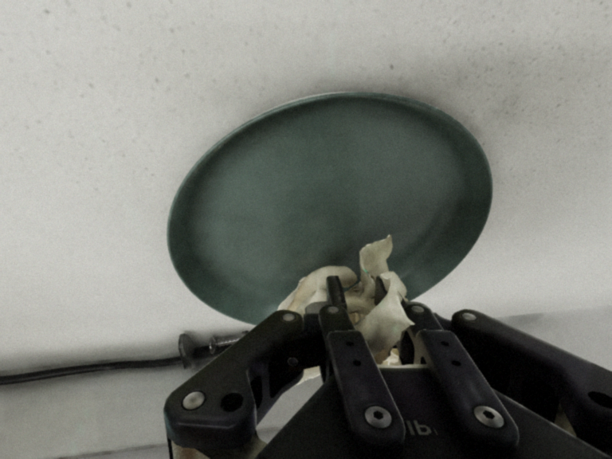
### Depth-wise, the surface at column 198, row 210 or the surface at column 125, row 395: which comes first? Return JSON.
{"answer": "surface at column 198, row 210"}

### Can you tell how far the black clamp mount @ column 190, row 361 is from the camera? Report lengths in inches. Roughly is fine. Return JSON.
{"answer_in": 15}

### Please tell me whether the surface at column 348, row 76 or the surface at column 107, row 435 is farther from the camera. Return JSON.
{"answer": "surface at column 107, row 435"}

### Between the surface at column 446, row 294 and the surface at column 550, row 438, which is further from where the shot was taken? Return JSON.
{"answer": "surface at column 446, row 294"}

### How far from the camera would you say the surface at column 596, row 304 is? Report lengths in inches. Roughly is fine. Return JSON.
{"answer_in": 19}

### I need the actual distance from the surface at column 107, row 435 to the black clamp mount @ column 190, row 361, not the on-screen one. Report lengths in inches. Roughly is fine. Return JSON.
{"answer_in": 4}

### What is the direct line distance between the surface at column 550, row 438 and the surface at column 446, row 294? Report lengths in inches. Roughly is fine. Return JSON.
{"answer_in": 14}

